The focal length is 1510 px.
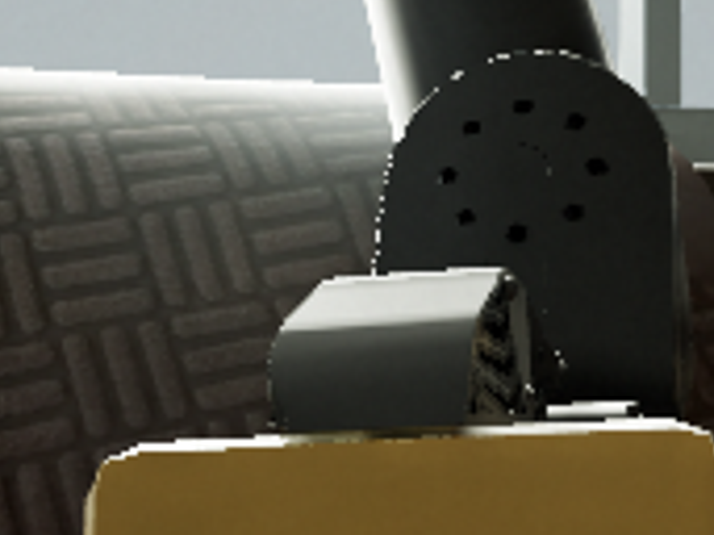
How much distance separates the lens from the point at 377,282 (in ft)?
0.73

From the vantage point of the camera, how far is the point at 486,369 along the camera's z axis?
200mm

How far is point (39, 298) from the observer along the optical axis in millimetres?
634

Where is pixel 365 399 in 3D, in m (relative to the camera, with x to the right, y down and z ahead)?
(0.001, 0.016, 0.188)

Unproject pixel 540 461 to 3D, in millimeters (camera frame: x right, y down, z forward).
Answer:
(22, 23, 180)

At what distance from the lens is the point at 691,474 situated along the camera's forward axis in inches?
7.05

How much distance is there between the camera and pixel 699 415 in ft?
2.23

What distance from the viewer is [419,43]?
1.558 ft

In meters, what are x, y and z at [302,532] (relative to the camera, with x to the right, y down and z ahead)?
(-0.006, 0.031, 0.178)

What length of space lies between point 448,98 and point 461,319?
0.719 ft

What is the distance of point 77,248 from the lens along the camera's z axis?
651mm

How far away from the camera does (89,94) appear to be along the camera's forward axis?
0.72 metres

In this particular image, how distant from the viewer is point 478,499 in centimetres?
17.9
